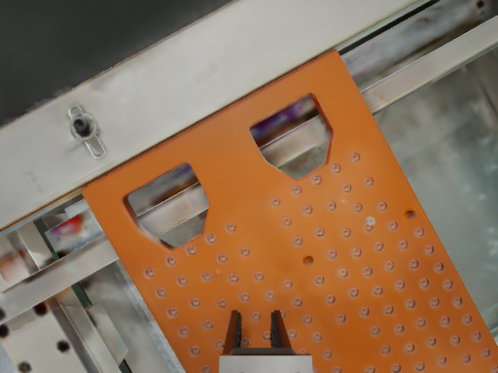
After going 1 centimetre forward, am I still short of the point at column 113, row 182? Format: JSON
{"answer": true}
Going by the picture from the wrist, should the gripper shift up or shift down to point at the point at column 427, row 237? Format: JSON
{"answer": "up"}
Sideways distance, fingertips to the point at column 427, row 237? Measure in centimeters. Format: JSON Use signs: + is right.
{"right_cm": 14.6}
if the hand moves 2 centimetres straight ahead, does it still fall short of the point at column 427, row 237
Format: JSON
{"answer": true}
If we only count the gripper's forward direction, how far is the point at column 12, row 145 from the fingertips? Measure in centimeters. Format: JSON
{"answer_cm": 3.2}
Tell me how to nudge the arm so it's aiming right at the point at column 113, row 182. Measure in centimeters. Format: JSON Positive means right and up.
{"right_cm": -11.6, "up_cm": 10.1}
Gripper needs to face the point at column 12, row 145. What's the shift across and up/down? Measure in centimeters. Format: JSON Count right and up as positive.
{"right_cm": -19.5, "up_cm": 13.1}
